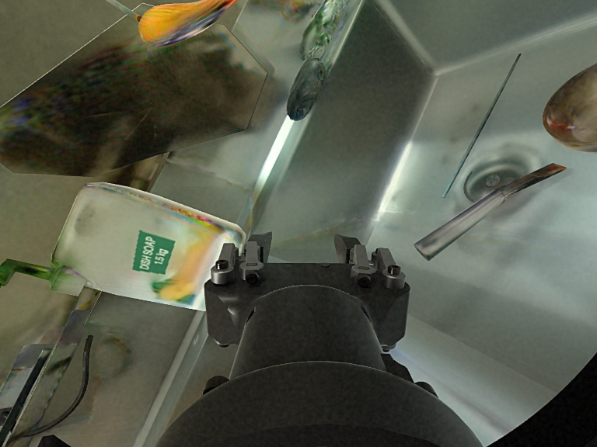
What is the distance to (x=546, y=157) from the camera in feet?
1.166

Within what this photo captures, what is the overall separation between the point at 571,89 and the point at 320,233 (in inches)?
15.13

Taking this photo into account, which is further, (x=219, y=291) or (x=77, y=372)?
(x=77, y=372)

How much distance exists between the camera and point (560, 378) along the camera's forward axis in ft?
0.881

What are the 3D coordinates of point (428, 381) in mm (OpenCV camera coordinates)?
(76, 92, 159)

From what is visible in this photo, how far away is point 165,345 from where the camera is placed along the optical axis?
49.1cm

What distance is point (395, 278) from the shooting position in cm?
11.8

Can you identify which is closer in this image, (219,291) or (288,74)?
(219,291)

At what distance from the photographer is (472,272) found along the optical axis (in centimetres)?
37.1

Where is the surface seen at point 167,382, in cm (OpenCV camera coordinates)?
(-23.1, 28.0, 48.1)

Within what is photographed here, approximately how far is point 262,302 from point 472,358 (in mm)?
269

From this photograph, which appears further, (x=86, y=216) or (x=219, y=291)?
(x=86, y=216)

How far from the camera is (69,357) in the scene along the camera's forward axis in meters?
0.398

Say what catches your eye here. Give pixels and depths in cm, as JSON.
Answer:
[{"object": "black rod", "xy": [11, 417], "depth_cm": 36.0}, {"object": "black cord", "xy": [89, 338], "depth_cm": 42.3}, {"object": "dark scourer", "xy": [295, 106], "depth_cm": 45.4}, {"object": "white detergent bottle", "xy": [144, 239], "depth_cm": 37.8}, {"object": "dark chopstick", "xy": [489, 112], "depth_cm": 44.4}, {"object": "orange teardrop", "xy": [181, 22], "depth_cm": 30.1}]

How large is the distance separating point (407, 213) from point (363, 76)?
0.265 meters

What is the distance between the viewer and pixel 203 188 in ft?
1.573

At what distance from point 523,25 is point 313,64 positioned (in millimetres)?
326

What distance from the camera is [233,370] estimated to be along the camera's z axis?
7.3 cm
